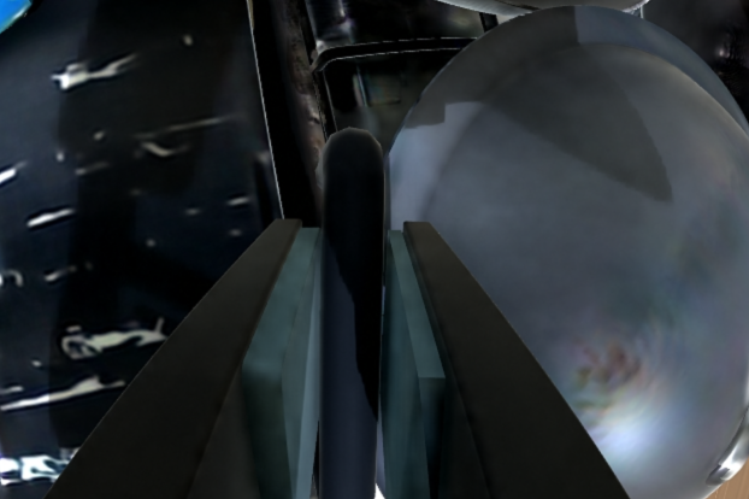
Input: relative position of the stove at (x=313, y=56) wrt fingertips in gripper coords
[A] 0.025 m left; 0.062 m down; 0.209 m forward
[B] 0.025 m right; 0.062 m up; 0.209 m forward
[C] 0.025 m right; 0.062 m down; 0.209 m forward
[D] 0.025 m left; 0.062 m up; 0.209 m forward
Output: D
